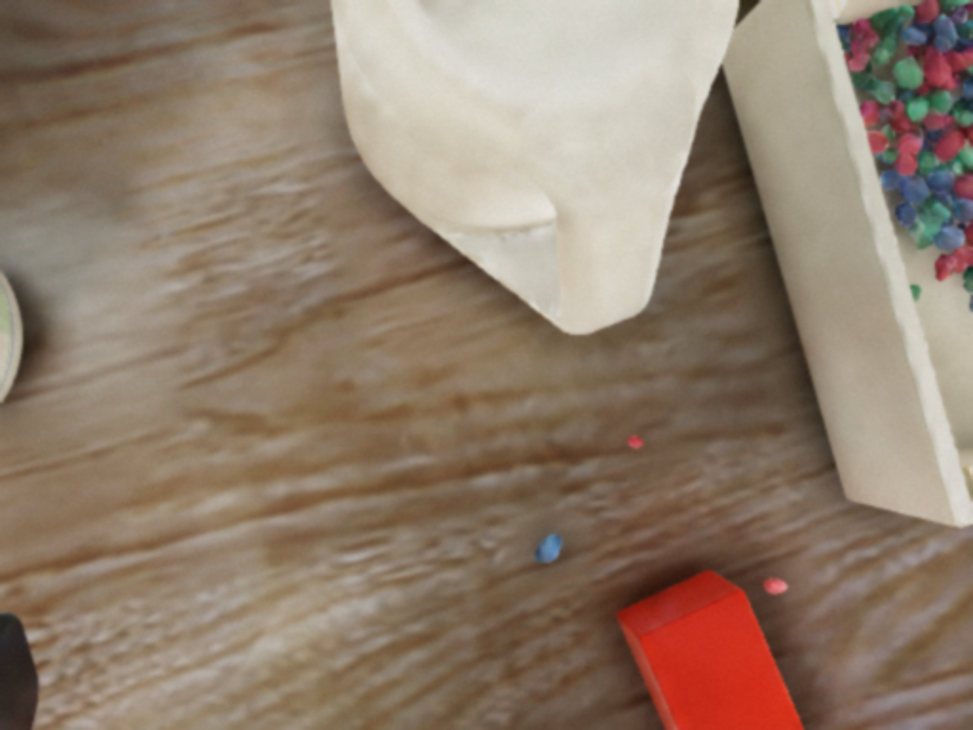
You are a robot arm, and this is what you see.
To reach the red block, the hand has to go right.
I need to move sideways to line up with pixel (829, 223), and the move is 3.1 inches to the right.
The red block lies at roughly 10.9 inches from the camera.
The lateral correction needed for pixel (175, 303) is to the left.
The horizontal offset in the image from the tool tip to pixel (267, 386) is 2.4 inches to the left.
